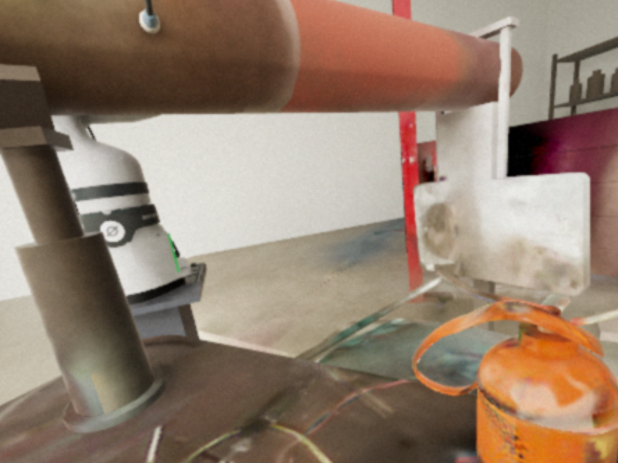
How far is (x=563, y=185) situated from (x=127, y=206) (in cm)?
76.1

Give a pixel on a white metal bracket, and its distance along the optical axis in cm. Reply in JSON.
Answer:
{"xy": [537, 237], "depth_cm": 62.0}

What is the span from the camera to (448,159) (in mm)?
742

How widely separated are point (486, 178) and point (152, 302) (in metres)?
0.703

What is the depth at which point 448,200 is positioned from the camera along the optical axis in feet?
2.485

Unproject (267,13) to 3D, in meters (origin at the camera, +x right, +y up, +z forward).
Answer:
(-0.039, 0.212, 0.346)

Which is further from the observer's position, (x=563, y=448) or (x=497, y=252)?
(x=497, y=252)

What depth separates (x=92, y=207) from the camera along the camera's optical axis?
20.79 inches

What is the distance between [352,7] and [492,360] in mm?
440

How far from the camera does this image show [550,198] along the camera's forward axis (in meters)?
0.594

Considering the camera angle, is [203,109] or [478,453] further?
[203,109]

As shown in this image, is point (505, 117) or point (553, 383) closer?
point (553, 383)

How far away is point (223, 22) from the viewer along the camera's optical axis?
31.8 centimetres

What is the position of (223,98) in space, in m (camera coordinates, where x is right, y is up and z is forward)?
(-0.087, 0.135, 0.354)

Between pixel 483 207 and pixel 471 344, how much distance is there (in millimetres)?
303

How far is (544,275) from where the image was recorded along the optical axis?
620 millimetres

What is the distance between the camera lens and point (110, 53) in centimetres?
27.4

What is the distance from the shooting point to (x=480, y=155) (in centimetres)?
68.4
